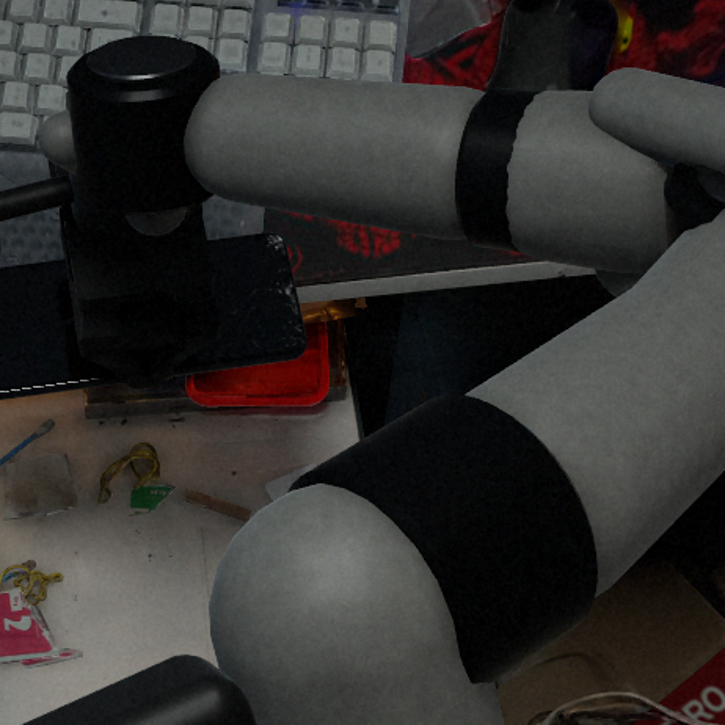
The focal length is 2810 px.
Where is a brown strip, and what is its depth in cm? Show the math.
Position in the image: (242, 515)
Edge pixels: (184, 494), (250, 516)
Apparent size = sqrt((250 - 184)^2 + (516 - 494)^2) = 70 px
Real size: about 3.9 cm
Distance from the camera = focal length * real size / apparent size = 2810 * 3.9 / 70 = 156.6 cm
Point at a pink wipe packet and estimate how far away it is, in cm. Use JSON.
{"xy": [11, 623], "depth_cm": 153.9}
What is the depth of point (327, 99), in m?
1.127
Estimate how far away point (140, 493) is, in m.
1.591
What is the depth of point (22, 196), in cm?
131.8
